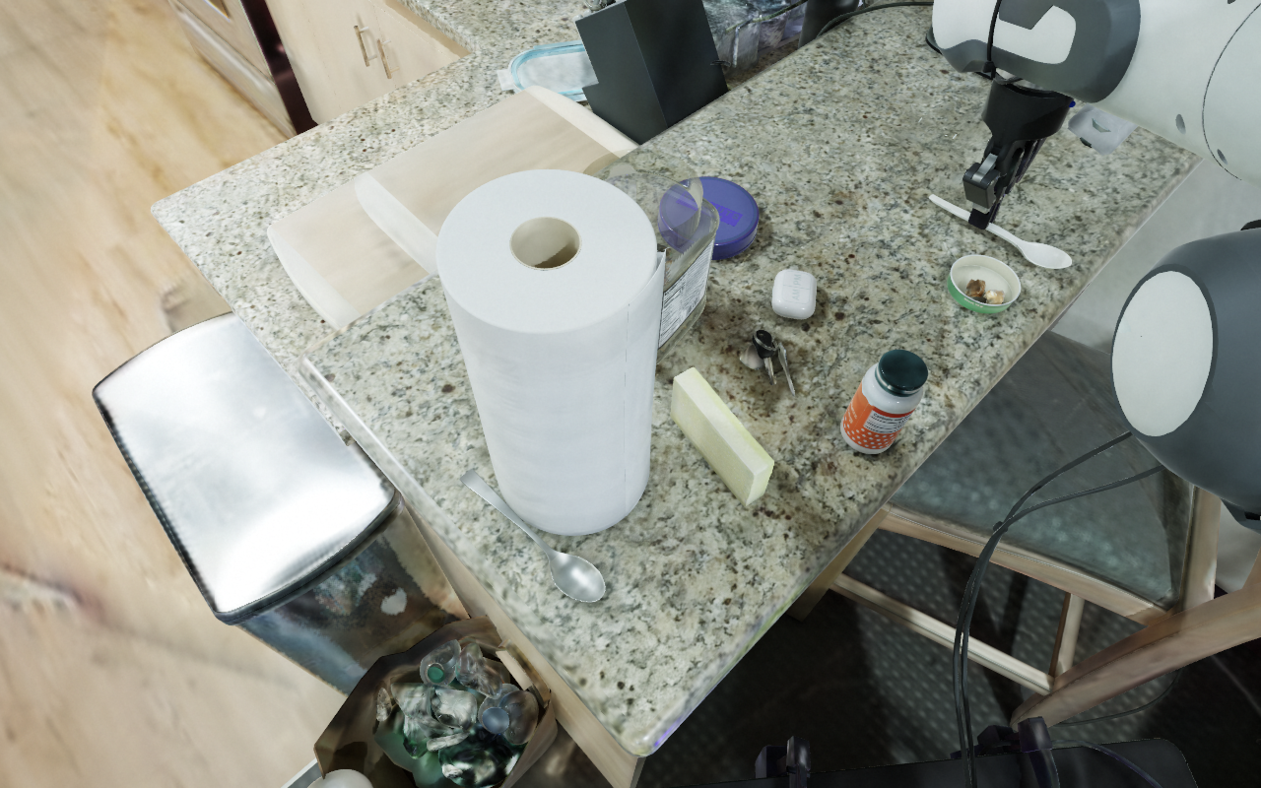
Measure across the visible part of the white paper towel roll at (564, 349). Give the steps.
Real span ~ 12.7 cm
Endpoints: (469, 376), (659, 323)
Span in the image = sqrt((659 - 469)**2 + (376 - 323)**2) = 197 px
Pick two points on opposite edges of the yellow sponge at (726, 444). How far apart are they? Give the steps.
Real span ~ 12.3 cm
Endpoints: (673, 380), (764, 490)
Span in the image = sqrt((764 - 673)**2 + (490 - 380)**2) = 143 px
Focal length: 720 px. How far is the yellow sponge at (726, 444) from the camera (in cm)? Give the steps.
Distance from the camera = focal length * real span / span in the image = 720 * 12.3 / 143 = 61.9 cm
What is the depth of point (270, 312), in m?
0.884
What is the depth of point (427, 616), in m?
1.265
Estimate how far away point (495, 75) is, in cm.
116.7
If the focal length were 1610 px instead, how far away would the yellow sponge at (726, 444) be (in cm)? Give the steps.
Distance from the camera = focal length * real span / span in the image = 1610 * 12.3 / 143 = 138.5 cm
